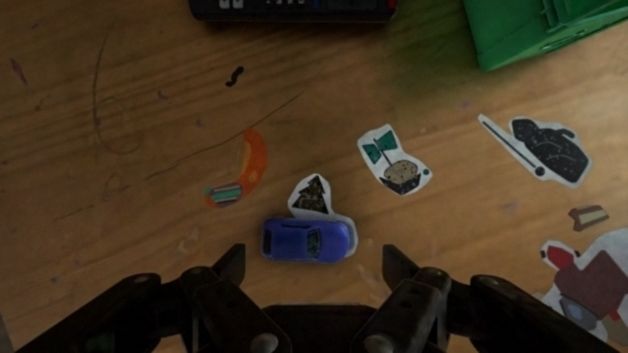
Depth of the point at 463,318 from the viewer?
8.0 cm
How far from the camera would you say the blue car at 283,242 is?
15.2 cm
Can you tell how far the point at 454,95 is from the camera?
17.1 cm
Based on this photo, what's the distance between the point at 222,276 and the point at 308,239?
6.7 cm
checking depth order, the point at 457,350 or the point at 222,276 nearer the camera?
the point at 222,276
